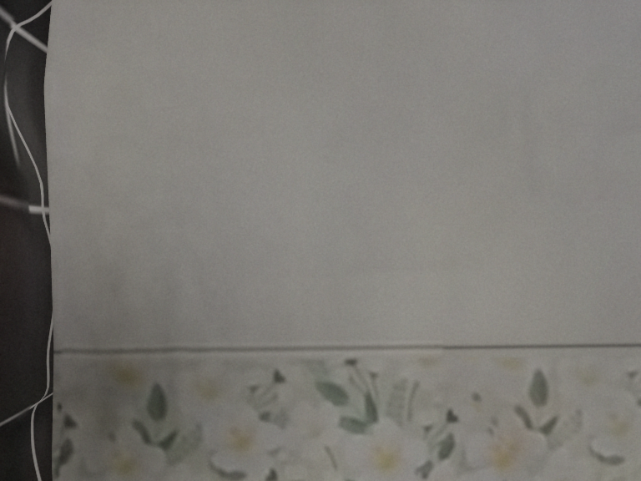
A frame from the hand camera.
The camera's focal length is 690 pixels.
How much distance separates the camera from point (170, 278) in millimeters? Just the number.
389

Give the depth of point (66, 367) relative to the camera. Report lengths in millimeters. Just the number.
388

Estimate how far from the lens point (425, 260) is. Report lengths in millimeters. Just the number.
393

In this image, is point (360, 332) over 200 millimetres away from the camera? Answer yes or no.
yes

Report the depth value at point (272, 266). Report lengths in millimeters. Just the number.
391

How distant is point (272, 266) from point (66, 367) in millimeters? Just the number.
129

